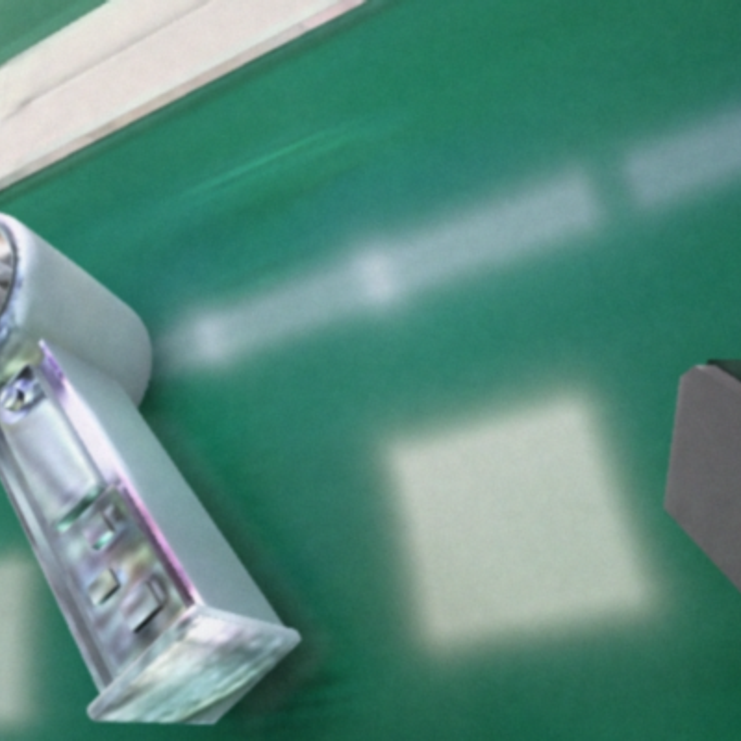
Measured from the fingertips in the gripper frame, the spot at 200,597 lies 1.5 centimeters left, 6.2 centimeters down and 5.3 centimeters forward.
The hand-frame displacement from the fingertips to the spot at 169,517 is 2.4 centimeters left, 5.9 centimeters down and 7.6 centimeters forward.
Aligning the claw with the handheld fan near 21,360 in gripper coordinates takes 6.7 centimeters left and 3.6 centimeters down.
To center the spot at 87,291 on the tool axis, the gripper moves 5.4 centimeters left and 2.5 centimeters down.
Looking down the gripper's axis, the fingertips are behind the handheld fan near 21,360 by 11.9 centimeters.
